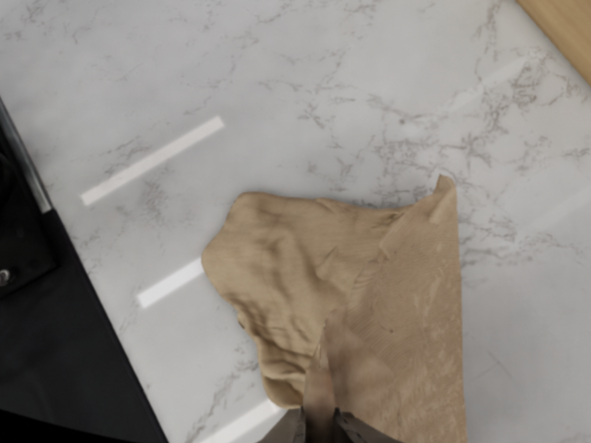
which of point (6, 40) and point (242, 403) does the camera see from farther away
point (6, 40)

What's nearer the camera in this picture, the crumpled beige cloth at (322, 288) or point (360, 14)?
crumpled beige cloth at (322, 288)

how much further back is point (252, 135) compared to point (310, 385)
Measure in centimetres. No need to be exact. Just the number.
19

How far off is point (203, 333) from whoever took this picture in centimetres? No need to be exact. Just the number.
26

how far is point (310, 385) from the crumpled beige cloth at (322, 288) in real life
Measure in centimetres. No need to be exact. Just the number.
16

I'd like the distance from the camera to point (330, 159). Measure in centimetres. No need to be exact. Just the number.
28

